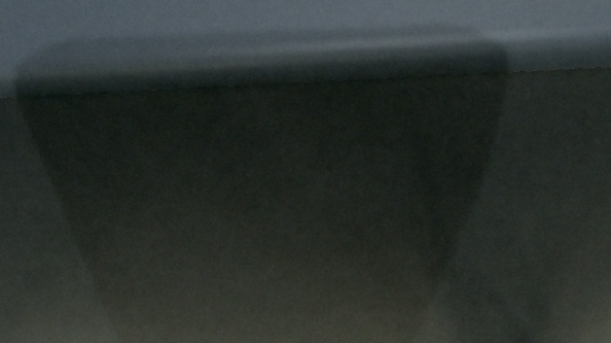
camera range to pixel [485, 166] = 5.2 cm
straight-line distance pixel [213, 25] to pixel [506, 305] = 4.6 cm
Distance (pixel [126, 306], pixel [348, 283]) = 2.4 cm
